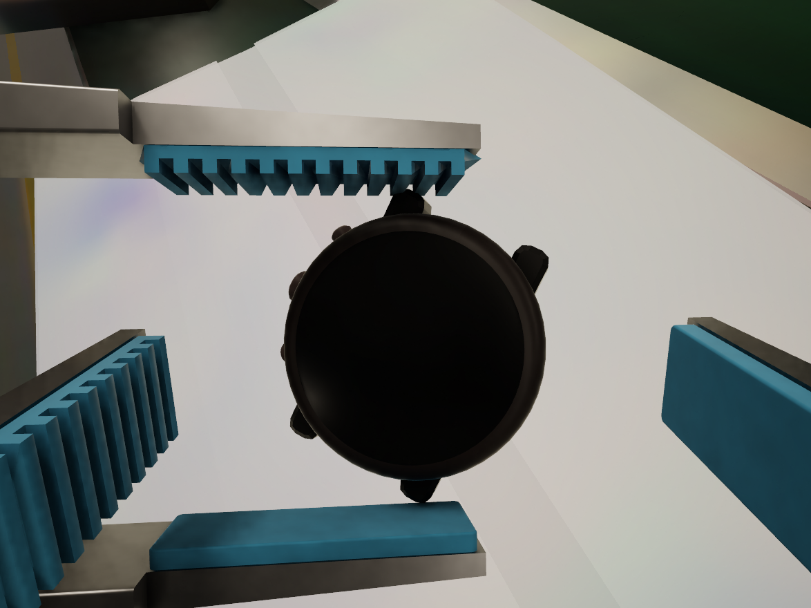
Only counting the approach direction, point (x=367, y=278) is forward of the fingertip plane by one centimetre.
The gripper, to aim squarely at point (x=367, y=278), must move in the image up.
